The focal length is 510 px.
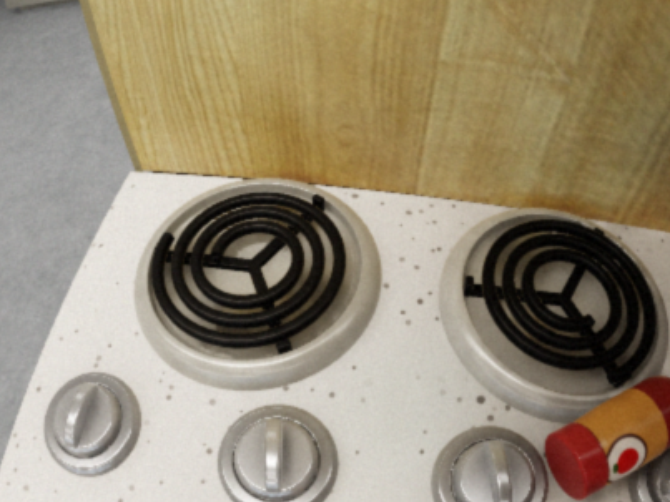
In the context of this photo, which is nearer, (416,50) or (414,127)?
(416,50)

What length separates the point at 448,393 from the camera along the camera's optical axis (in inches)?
9.20

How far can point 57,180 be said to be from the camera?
1.162 meters

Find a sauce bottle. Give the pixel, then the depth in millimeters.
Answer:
[667, 411], 182 millimeters

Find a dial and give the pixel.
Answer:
(87, 426)

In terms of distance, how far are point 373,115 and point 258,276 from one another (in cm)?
10.8

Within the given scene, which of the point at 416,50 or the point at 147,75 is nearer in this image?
the point at 416,50

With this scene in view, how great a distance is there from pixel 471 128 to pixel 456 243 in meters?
0.066

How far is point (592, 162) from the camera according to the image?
268mm

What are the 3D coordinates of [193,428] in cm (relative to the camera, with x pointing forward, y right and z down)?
(22.4, -6.8, 8.3)

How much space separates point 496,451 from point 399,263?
12.1 cm

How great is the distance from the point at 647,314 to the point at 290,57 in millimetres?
237

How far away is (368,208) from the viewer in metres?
0.309

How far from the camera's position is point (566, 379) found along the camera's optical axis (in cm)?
23.1

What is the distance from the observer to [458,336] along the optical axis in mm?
244

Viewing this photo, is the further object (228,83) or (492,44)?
(228,83)

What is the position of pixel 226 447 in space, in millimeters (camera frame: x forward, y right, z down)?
(212, -50, 87)

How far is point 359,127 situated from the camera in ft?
0.926

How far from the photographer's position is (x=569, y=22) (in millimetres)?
207
